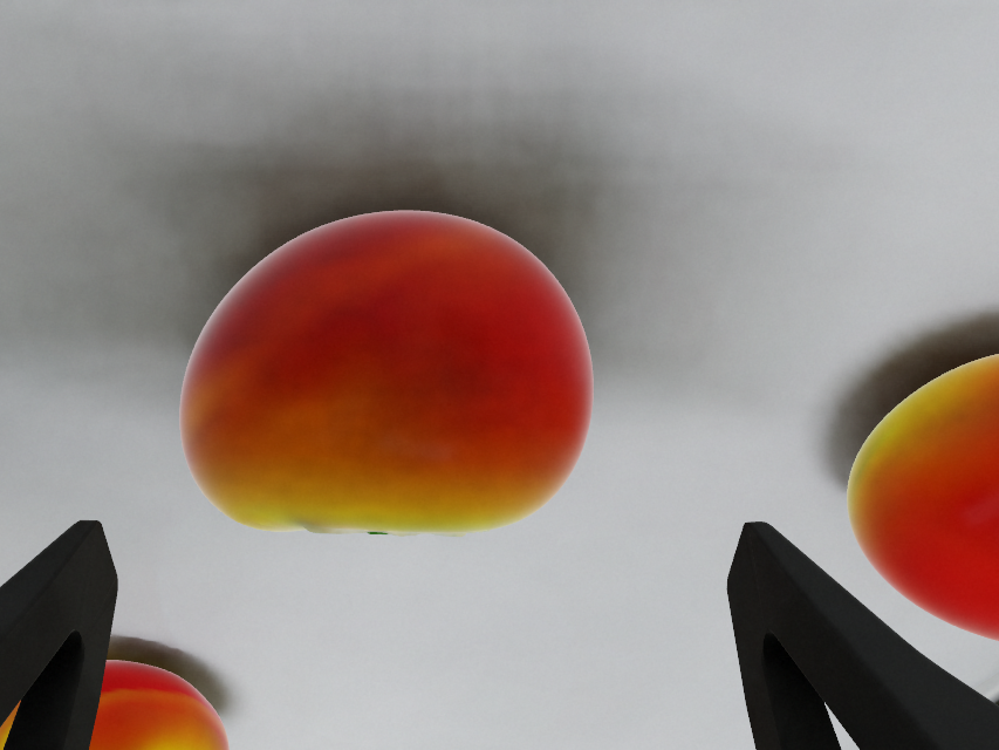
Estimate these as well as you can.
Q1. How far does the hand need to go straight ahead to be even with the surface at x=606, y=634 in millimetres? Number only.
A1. 92

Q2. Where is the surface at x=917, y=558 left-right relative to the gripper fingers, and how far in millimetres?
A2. 102 right

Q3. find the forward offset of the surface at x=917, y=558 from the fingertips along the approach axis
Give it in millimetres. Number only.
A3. 39

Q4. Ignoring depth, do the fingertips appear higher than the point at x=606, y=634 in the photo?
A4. yes

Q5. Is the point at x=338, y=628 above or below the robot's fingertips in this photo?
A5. below

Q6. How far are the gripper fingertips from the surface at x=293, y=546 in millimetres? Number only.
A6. 134

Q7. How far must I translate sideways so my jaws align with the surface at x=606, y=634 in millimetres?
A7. 58 right

